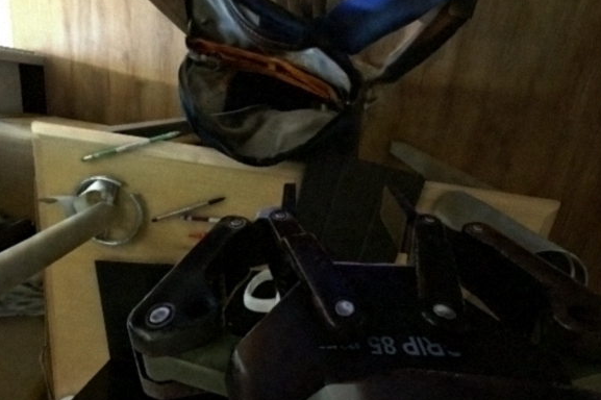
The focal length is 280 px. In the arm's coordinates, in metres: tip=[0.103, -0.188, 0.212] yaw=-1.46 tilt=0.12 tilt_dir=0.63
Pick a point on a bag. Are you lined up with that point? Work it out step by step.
Bag: pixel (265, 106)
Spot straight below the gripper: (326, 140)
Gap right in the picture ≈ -0.103 m
Gap up in the picture ≈ 0.043 m
Picture right, in the arm's axes = (cos(yaw), sin(yaw)) = (cos(-1.46), sin(-1.46)) = (0.111, -0.994)
Picture up, in the arm's axes = (-sin(yaw), cos(yaw)) = (0.994, 0.111)
Move = gap right × picture right + gap up × picture up = -0.103 × (0.111, -0.994) + 0.043 × (0.994, 0.111) = (0.031, 0.107) m
New position = tip + move = (0.103, -0.188) + (0.031, 0.107) = (0.134, -0.081) m
Distance to move = √(0.031² + 0.107²) = 0.111 m
Lined up (within 0.02 m)? 0.111 ≥ 0.02, so no
